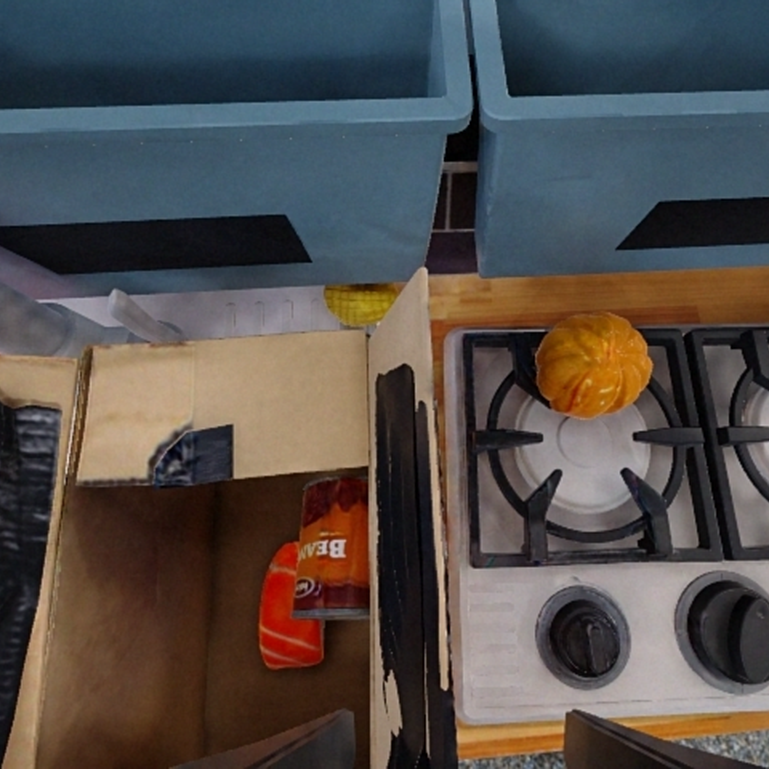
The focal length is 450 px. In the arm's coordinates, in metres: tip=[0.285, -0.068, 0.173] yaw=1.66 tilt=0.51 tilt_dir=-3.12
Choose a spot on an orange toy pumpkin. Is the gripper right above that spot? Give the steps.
Orange toy pumpkin: pixel (606, 343)
Where the gripper would land: (443, 596)
Offset right in the picture ≈ 0.081 m
Offset up in the picture ≈ 0.127 m
Picture right, in the arm's axes = (cos(yaw), sin(yaw)) = (cos(1.66), sin(1.66)) = (-0.089, 0.996)
Picture up, in the arm's axes = (-sin(yaw), cos(yaw)) = (-0.996, -0.089)
Move = offset right · picture right + offset up · picture up = 0.081 · (-0.089, 0.996) + 0.127 · (-0.996, -0.089) = (-0.134, 0.069) m
New position = tip + move = (0.285, -0.068) + (-0.134, 0.069) = (0.151, 0.001) m
Length of the move = √((-0.134)² + 0.069²) = 0.151 m
Lined up (within 0.02 m)? 0.151 ≥ 0.02, so no
